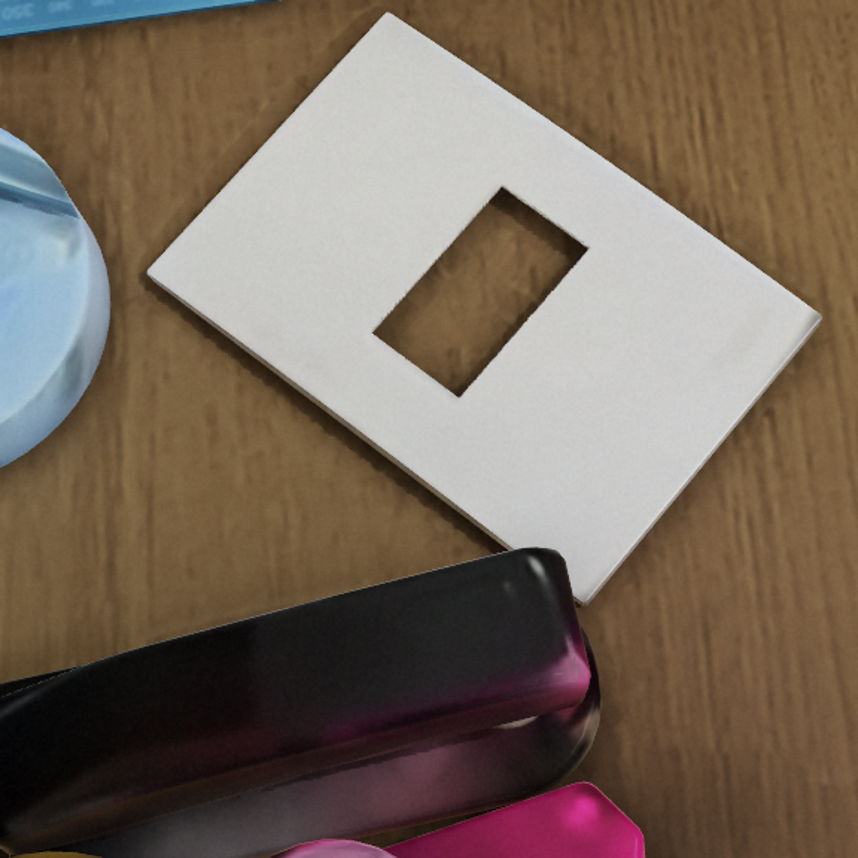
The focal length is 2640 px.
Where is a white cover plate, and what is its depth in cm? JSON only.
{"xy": [405, 183], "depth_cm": 59.2}
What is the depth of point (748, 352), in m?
0.575
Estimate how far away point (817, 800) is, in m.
0.544
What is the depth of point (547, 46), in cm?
61.0
